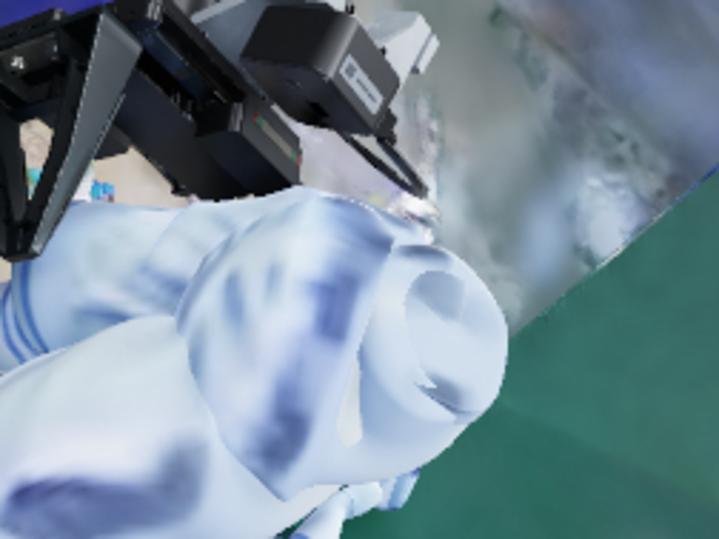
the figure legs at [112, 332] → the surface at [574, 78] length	63.0 centimetres
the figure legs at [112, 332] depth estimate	25.4 centimetres
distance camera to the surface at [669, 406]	117.7 centimetres
